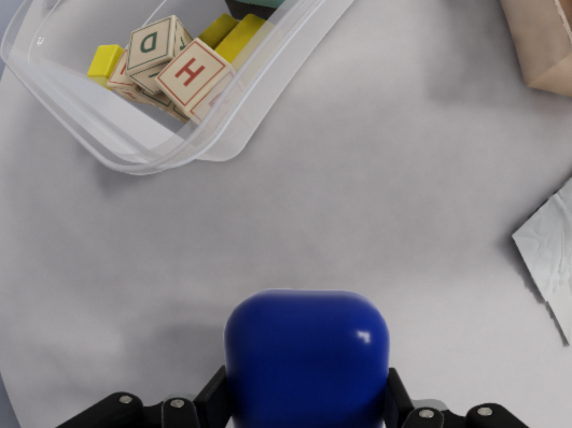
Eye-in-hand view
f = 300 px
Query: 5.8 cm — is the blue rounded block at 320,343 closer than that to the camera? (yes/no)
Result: No.
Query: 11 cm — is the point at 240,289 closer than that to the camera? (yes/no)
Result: No.
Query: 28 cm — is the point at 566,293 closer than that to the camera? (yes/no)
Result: Yes.
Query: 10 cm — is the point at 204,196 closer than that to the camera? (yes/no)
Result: No.
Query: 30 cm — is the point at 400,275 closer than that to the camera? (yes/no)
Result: Yes.
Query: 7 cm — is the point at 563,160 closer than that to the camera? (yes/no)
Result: No.
